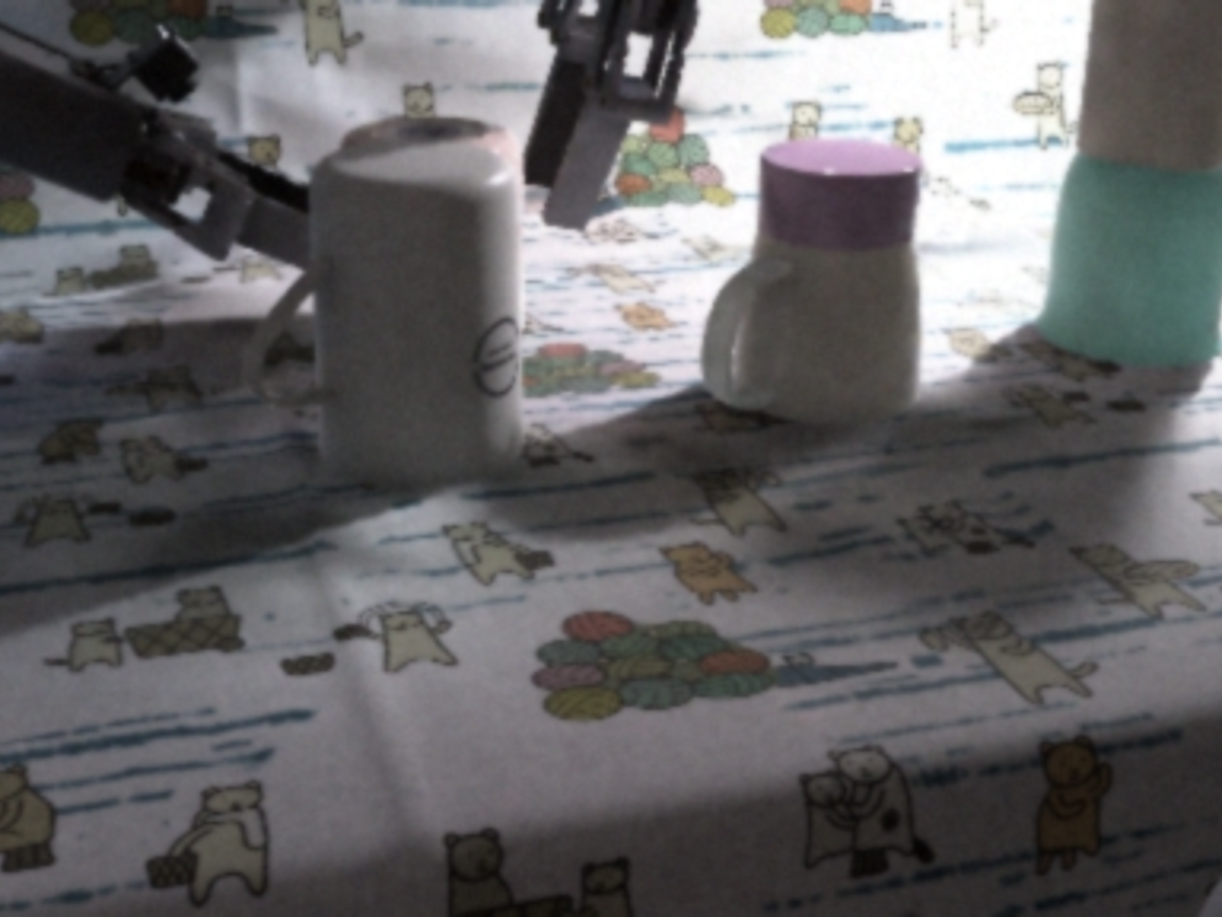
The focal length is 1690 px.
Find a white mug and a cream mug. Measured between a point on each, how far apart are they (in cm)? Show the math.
White mug: pixel (443, 348), depth ~ 60.8 cm
Cream mug: pixel (825, 304), depth ~ 67.1 cm
Gap in the image plane ~ 14.8 cm
Depth gap = 67.1 - 60.8 = 6.3 cm
Distance = sqrt(gap in the image plane**2 + depth gap**2) = sqrt(14.8**2 + 6.3**2) = 16.1 cm
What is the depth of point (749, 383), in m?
0.701
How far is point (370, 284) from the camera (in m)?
0.599
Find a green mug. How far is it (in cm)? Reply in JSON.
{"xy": [1156, 281], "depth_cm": 74.0}
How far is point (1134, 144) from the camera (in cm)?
73.0
